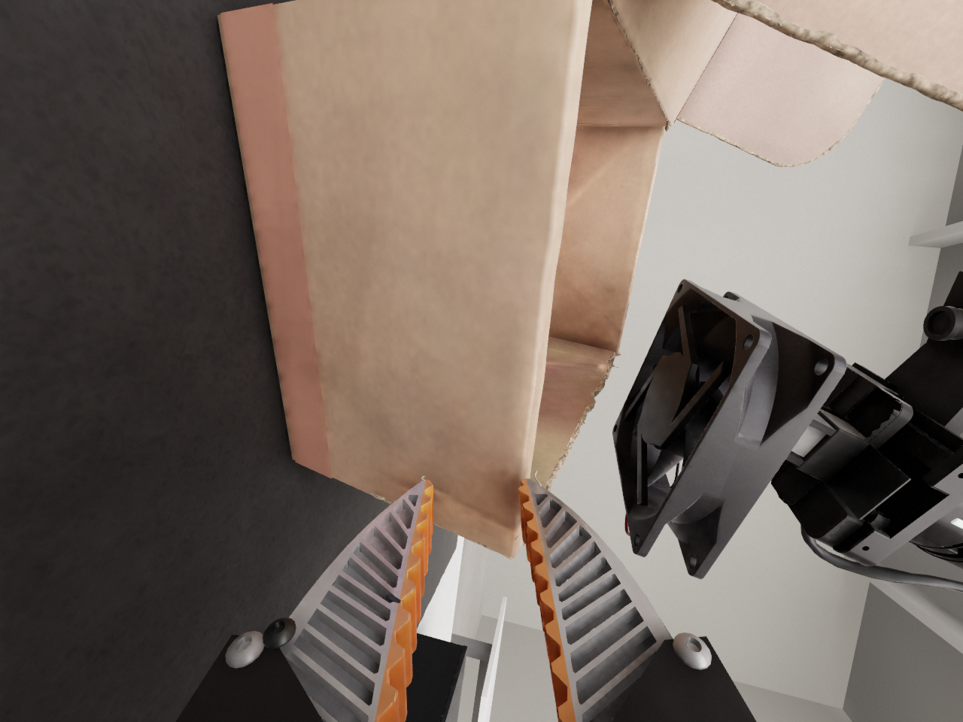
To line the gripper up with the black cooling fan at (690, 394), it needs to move 0.081 m to the right.
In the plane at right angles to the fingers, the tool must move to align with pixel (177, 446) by 0.072 m to the left and 0.012 m up.
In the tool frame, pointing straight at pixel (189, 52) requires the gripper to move up.
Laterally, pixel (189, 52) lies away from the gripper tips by 0.061 m to the left.
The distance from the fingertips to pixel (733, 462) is 0.088 m.
